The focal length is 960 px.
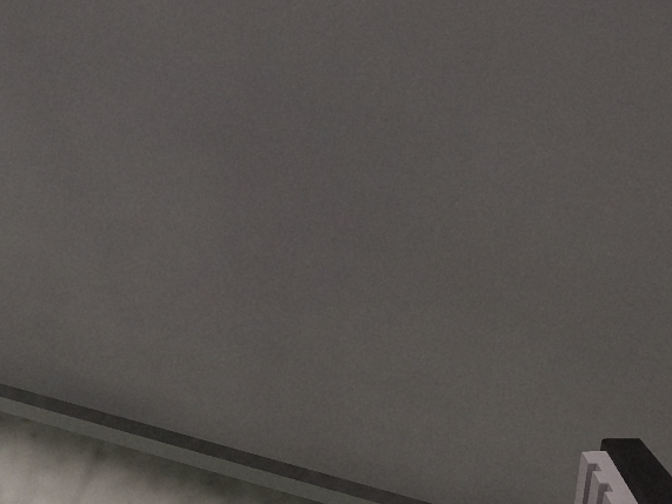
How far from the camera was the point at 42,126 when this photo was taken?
46.9 centimetres

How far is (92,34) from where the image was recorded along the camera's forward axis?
0.396 meters

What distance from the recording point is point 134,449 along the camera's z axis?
2.972 ft

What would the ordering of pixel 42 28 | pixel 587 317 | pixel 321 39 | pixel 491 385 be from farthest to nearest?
pixel 491 385, pixel 587 317, pixel 42 28, pixel 321 39

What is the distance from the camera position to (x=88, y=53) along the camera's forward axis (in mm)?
408

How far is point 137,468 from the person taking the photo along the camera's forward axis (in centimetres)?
89.7

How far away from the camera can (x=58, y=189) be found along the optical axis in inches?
20.54

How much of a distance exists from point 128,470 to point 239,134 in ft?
1.818

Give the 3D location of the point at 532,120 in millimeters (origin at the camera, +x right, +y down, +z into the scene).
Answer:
(75, -50, 372)

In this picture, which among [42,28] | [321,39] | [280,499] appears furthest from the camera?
[280,499]

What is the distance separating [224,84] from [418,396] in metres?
0.303

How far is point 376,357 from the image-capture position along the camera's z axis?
1.967 ft

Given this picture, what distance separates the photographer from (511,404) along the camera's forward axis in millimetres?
605

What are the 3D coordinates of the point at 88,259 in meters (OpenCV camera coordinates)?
(-0.155, 0.005, 0.591)

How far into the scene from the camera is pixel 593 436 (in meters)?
0.612

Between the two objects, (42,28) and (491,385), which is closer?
(42,28)

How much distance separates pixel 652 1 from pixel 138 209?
29.8 centimetres

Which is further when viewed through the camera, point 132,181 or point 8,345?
point 8,345

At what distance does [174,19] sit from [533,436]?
390 mm

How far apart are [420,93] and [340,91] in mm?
33

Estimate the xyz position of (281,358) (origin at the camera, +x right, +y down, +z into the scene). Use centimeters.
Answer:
(-3.7, 7.2, 64.3)

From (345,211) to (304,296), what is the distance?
104 mm

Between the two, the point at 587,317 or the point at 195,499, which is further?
the point at 195,499
